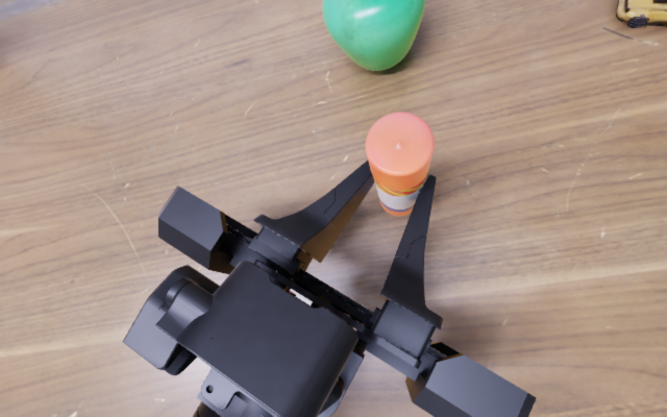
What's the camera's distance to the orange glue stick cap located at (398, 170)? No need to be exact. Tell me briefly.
Roughly 14 centimetres.

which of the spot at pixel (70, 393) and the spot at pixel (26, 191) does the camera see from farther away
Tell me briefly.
The spot at pixel (26, 191) is the more distant one.

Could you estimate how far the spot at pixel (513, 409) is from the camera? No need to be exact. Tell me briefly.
Its depth is about 13 centimetres.

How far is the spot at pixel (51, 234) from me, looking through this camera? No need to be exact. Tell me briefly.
32 centimetres or so.

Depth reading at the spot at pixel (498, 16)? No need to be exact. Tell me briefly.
The spot at pixel (498, 16) sits about 28 centimetres away.

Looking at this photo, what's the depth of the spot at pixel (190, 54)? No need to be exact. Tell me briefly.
Estimated at 33 centimetres.

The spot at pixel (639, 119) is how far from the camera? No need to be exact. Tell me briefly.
The spot at pixel (639, 119) sits about 25 centimetres away.

